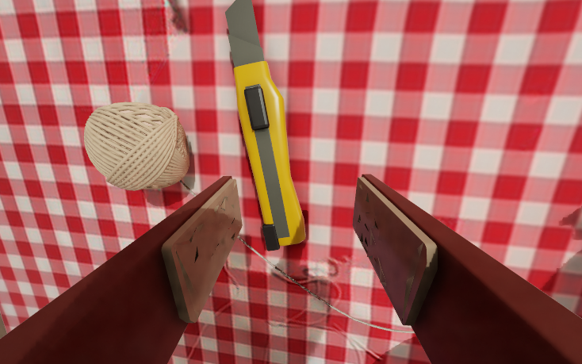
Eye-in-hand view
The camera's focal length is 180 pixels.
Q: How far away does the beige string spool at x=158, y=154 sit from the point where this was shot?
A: 0.098 m
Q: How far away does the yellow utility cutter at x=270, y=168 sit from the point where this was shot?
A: 0.121 m
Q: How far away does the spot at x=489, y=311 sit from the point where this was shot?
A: 0.024 m
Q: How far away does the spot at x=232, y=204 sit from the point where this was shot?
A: 0.065 m
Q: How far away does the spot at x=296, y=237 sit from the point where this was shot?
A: 0.131 m
